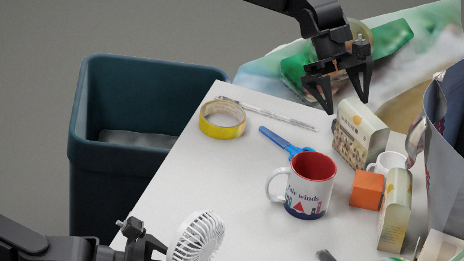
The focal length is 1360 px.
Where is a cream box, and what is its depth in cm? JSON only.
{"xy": [391, 241], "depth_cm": 236.2}
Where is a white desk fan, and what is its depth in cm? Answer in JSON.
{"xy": [199, 237], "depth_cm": 207.9}
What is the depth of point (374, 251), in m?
2.378
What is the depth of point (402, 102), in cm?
331.0
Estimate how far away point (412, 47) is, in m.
3.457
